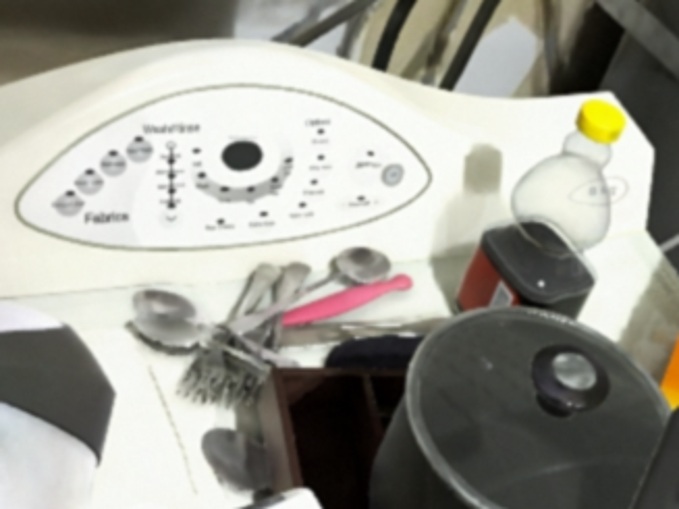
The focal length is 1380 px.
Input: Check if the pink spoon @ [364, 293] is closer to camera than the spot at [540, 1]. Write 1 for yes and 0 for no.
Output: 1
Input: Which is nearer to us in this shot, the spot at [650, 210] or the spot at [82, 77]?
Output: The spot at [82, 77].
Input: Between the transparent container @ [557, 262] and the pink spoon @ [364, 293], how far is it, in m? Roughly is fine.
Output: The distance is about 0.2m.
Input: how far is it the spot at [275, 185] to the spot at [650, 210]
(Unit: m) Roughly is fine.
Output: Around 0.5m.
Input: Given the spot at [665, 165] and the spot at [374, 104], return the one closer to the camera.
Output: The spot at [374, 104] is the nearer one.
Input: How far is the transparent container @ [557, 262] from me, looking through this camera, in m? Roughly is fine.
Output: Depth: 1.1m.
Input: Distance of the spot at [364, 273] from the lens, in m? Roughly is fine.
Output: Maybe 1.2m.
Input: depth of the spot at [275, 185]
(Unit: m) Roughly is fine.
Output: It's roughly 1.2m from the lens.
